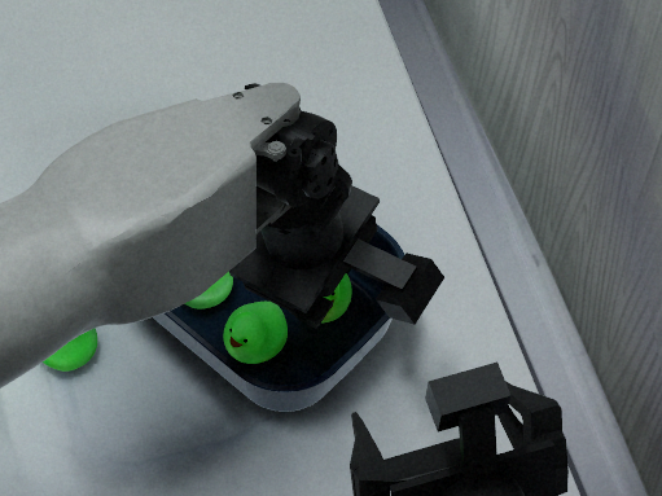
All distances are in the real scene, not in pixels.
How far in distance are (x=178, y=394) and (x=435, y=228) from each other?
0.253 m

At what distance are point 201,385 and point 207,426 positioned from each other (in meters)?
0.035

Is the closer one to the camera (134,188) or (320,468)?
(134,188)

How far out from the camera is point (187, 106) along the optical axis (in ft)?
3.490

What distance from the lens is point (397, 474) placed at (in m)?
1.005

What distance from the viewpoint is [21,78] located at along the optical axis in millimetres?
1439

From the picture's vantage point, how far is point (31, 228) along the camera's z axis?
0.985m

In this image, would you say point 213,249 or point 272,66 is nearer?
point 213,249

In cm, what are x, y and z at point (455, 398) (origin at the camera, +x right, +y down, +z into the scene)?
(7.0, 8.5, 95.1)

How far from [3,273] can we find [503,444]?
0.466 m

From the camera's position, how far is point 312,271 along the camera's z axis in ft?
3.927

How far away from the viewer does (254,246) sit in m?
1.096

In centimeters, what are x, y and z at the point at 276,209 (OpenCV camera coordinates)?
(-3.6, -2.6, 112.0)

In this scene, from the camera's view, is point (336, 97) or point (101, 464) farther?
point (336, 97)

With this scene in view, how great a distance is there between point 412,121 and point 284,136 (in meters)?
0.367

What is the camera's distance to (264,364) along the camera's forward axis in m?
1.303

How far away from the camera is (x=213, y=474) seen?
1259 mm
